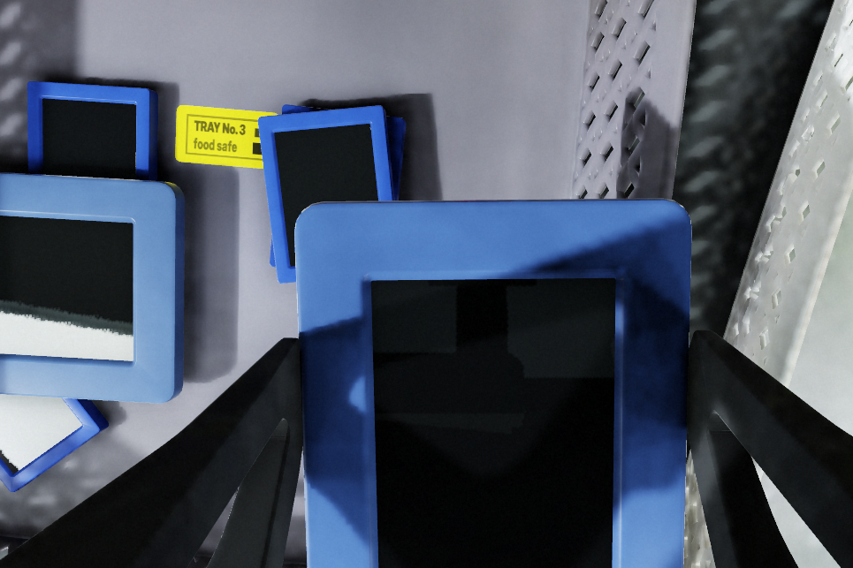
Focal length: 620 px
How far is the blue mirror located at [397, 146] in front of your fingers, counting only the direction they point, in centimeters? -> Something like 10.3 cm.
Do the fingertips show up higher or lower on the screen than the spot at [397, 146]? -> The fingertips are lower in the photo.
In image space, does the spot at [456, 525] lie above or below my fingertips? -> In the picture, the spot at [456, 525] is below the fingertips.
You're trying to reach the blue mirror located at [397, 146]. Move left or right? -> Pretty sure it's left.
